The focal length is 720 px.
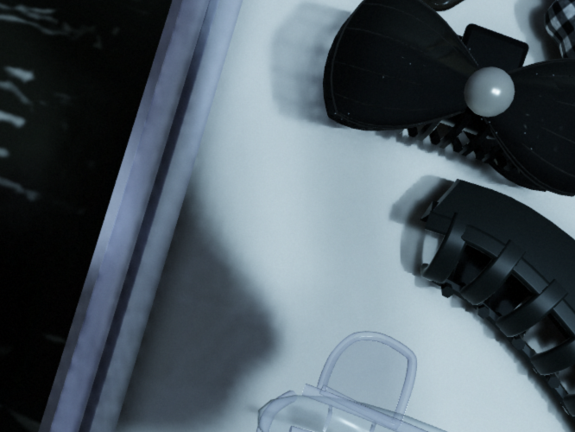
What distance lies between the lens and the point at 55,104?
202 millimetres

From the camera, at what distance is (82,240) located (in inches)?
7.77

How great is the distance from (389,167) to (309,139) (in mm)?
23

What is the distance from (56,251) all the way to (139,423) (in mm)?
51

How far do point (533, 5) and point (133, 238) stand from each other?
13.1cm

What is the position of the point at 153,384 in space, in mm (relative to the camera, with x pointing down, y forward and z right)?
(44, 189, -35)

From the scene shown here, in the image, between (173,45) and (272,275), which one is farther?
(272,275)

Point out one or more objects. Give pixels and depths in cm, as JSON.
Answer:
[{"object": "black bow hair clip", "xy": [571, 99], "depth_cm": 16.6}]

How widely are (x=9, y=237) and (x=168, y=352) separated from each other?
0.05 m

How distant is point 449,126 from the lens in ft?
0.62

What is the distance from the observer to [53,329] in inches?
7.64

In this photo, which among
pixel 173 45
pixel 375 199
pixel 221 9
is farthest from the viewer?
pixel 375 199

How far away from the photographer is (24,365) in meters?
0.19

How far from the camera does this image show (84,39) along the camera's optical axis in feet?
0.67

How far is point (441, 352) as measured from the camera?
7.56 inches

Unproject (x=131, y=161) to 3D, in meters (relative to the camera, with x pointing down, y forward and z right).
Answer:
(-0.011, 0.140, -0.030)

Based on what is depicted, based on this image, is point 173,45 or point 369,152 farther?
point 369,152

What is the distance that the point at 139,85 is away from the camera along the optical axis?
20.4 cm
